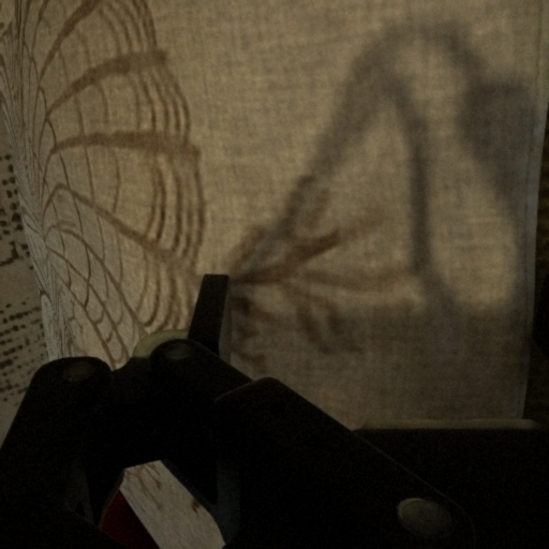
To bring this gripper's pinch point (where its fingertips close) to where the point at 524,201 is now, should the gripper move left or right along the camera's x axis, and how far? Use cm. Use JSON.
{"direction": "right", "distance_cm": 2.9}

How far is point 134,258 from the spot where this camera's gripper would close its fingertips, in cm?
7.7

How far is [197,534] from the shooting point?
215mm

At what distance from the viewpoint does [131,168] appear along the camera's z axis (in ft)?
0.581

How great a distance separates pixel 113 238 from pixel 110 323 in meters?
0.044

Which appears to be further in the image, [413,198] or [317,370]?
[317,370]

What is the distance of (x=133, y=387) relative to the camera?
112 millimetres

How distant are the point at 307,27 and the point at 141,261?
8.8 cm

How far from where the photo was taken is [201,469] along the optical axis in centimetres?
11.5

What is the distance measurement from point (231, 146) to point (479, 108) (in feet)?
0.208

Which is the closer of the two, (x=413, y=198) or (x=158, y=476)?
(x=413, y=198)

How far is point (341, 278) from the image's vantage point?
149 millimetres

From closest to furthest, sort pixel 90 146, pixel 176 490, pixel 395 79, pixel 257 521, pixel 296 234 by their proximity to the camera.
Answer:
1. pixel 257 521
2. pixel 395 79
3. pixel 296 234
4. pixel 90 146
5. pixel 176 490

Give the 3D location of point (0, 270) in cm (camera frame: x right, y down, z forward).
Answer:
(-20.8, -0.3, 43.5)

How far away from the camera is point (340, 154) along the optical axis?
0.461ft

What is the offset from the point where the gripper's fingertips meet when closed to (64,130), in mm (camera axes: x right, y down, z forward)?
(-105, -54, 33)

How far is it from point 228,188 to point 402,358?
0.214 ft

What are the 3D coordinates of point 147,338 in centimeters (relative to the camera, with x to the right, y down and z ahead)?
(-2.9, 1.4, 12.8)

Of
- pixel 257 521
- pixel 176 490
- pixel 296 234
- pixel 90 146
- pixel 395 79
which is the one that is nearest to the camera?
pixel 257 521

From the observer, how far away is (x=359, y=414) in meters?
0.156

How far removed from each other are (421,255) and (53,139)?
148 mm

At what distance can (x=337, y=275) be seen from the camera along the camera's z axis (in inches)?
5.88

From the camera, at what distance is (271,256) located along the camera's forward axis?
0.157 meters

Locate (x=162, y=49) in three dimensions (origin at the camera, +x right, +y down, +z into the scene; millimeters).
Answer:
(-31, -63, 161)

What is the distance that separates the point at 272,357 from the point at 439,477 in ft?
0.272

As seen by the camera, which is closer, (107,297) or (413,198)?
(413,198)

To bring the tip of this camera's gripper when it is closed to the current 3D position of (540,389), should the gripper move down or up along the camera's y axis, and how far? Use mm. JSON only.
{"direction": "down", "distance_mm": 38}
